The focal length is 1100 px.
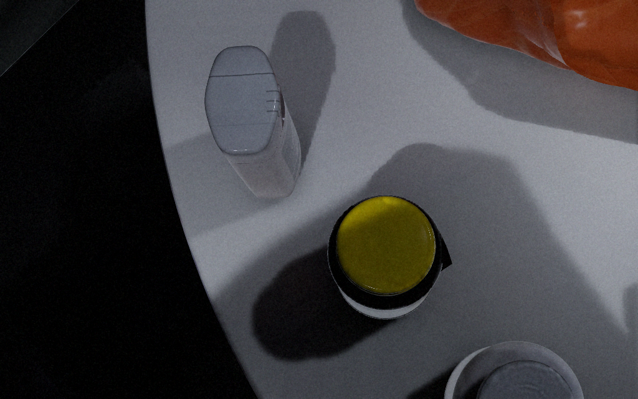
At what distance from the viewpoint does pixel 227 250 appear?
55.5 centimetres

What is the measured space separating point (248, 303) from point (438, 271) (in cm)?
12.2

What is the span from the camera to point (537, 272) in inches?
21.44

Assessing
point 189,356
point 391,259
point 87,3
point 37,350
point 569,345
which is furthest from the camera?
point 87,3

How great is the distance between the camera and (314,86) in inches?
22.29

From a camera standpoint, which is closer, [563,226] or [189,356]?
[563,226]

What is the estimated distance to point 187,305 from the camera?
1.616 metres

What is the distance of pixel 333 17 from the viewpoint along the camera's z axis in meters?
0.571

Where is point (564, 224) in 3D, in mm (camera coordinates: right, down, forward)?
(122, 13, 547)

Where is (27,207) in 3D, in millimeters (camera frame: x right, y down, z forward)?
(-440, 13, 1662)

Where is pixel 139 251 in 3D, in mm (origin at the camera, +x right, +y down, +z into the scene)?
(-267, 77, 1636)

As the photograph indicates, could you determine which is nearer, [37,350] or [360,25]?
[360,25]

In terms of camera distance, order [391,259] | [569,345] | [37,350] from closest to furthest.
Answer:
1. [391,259]
2. [569,345]
3. [37,350]

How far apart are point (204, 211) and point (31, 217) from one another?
1163 millimetres

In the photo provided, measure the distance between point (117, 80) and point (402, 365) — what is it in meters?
1.226

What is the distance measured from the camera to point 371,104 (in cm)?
56.3

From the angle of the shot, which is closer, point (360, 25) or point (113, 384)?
point (360, 25)

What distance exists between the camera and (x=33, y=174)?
65.77 inches

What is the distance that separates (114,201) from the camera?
1.653m

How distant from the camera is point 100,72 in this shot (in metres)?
1.690

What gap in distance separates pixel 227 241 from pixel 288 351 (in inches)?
2.51

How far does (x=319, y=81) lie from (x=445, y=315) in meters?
0.135

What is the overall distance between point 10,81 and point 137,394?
521mm
